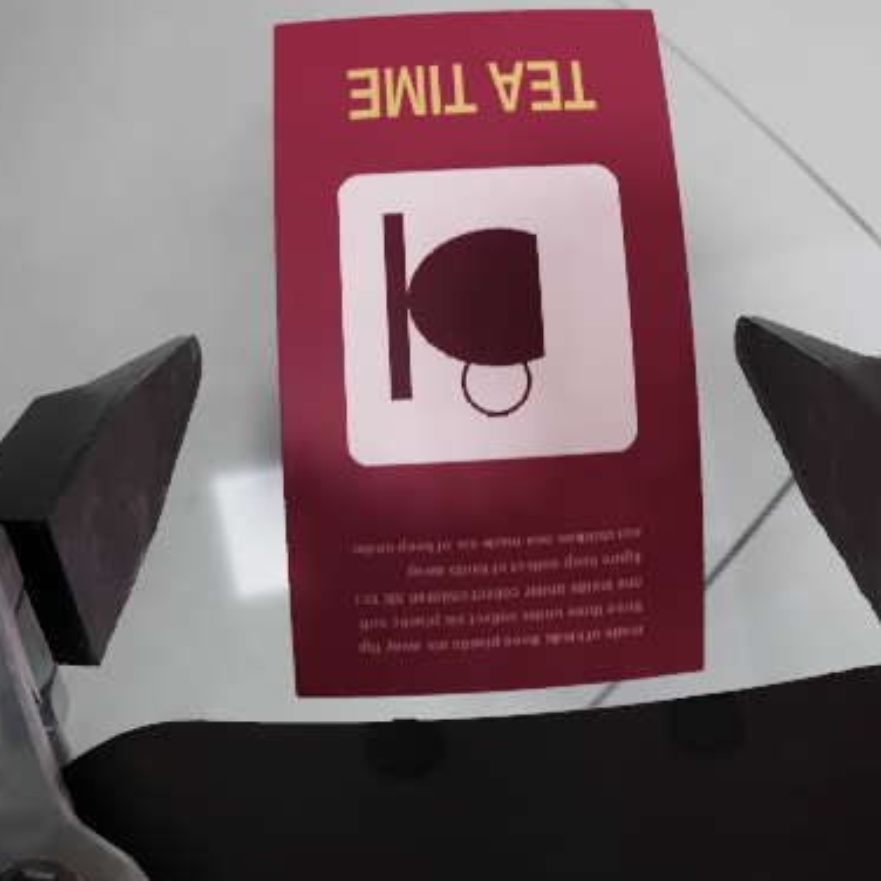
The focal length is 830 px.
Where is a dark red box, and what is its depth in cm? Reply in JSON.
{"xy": [507, 233], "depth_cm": 12.0}
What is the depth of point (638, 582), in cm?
11.4
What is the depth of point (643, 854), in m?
0.04
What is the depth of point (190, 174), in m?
0.20
